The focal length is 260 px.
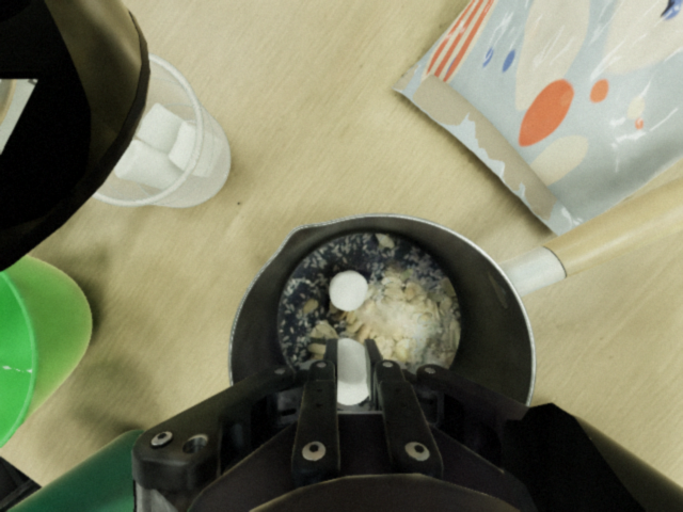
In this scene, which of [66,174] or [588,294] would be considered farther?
[588,294]

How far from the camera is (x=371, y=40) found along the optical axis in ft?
0.679

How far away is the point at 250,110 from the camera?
0.695ft

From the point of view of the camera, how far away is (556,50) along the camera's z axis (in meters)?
0.160

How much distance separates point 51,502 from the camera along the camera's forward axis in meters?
0.153

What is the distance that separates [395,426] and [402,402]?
0.038 ft

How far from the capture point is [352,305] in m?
0.180

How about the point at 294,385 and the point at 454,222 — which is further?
the point at 454,222

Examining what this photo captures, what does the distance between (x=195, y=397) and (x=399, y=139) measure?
0.279 m

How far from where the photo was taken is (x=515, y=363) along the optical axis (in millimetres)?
148

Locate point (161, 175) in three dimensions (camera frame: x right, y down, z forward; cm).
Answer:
(-13.1, -5.9, 18.9)

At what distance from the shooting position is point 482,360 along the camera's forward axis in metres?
0.180

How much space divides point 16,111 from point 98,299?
0.149 m

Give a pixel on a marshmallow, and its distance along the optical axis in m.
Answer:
[345, 299], 0.179 m

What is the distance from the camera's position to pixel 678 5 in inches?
5.22

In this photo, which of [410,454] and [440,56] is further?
[440,56]

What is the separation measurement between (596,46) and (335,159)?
0.169 metres

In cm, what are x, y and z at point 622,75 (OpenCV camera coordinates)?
(16.3, -10.5, 14.9)
